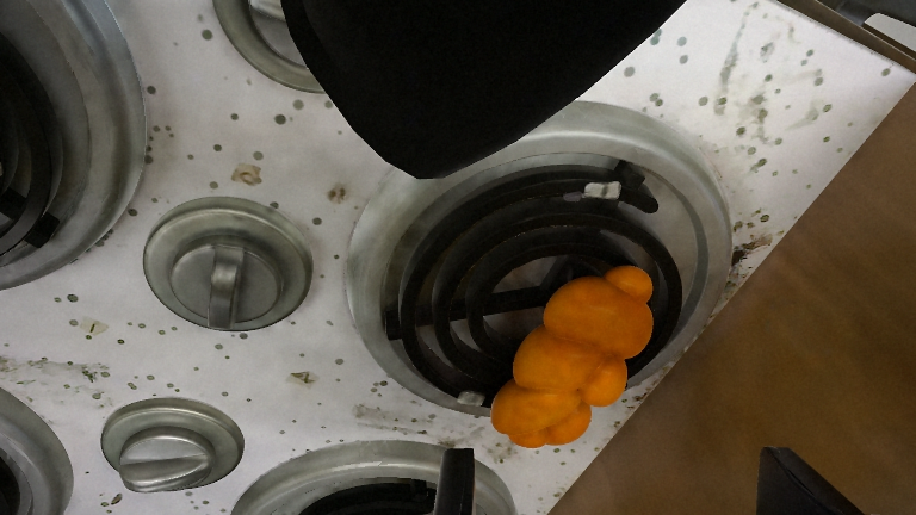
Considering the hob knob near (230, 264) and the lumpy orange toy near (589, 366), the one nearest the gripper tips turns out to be the lumpy orange toy.
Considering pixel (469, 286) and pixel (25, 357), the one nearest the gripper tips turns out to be pixel (469, 286).
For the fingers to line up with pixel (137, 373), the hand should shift 15.8 centimetres left.
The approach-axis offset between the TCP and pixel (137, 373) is 8.6 centimetres.
